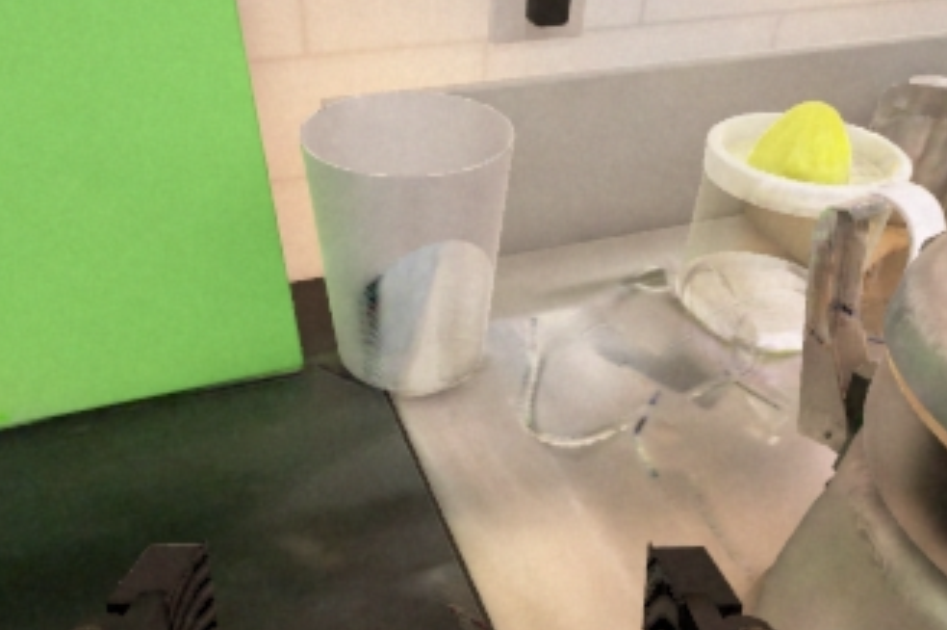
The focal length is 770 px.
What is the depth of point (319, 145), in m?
0.561
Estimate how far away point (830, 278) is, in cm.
36.8
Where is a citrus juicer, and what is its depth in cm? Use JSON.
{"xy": [763, 148], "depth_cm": 61.7}
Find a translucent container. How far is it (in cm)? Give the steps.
Location: (451, 154)
Edge pixels: (405, 92), (405, 392)
Size in the image = 392 − 92 = 300 px
Actual size ≈ 23.0 cm
Distance = focal length × actual size ÷ size in the image = 770 × 23.0 ÷ 300 = 59.0 cm
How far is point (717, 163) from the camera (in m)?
0.610
